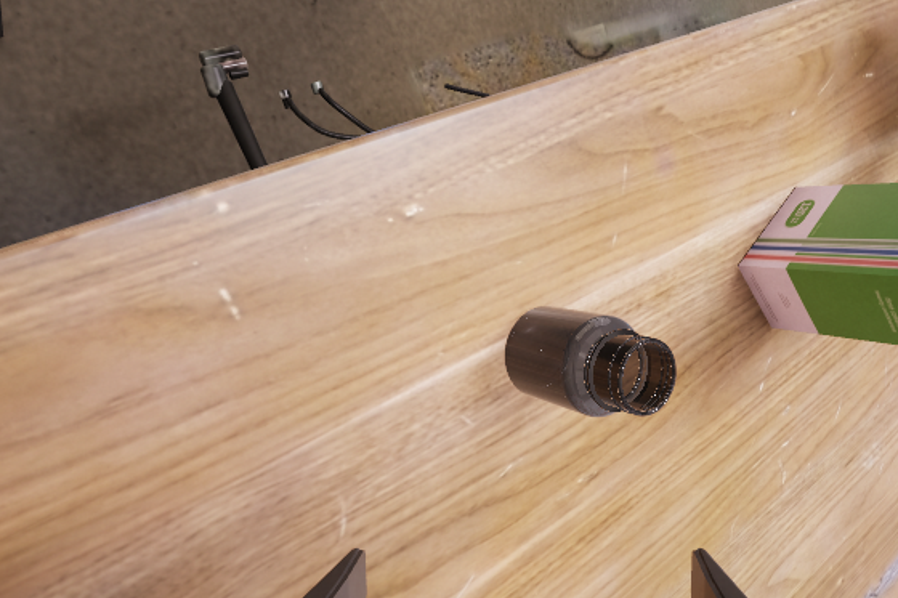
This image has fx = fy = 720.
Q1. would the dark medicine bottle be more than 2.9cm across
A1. Yes

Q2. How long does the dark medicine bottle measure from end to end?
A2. Approx. 8cm

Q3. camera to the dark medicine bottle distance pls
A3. Approx. 31cm

